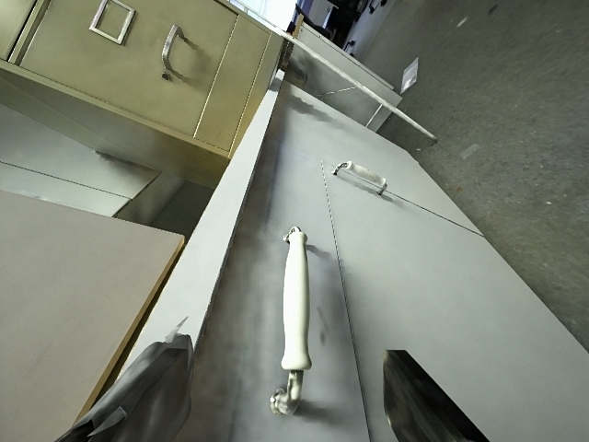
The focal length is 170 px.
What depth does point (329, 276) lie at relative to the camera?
19.1 centimetres

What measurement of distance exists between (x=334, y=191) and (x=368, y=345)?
0.769ft

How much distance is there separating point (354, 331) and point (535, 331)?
17.22 inches

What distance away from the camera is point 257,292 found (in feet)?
0.48

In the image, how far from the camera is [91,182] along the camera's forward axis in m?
0.80

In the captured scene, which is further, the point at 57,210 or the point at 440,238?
the point at 440,238

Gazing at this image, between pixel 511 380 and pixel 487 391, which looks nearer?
pixel 487 391

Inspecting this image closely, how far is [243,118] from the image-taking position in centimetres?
45.1

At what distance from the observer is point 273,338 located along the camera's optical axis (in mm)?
131

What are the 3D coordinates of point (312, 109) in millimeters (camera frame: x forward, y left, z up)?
(645, -67, 416)

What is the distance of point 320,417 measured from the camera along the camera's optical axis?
4.51 inches

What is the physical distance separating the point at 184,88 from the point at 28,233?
39.2 centimetres

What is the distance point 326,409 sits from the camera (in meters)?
0.12

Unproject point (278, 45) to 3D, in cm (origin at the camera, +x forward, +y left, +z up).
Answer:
(48.0, 4.5, 48.6)

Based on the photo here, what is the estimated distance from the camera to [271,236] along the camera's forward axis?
0.627ft

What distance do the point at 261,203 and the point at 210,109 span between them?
1.210 ft

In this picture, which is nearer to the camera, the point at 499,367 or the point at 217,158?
the point at 499,367

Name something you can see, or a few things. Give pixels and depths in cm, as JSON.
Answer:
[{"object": "clear bag", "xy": [412, 69], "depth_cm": 131.9}, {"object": "white tubular rack", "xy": [289, 64], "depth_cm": 82.1}]
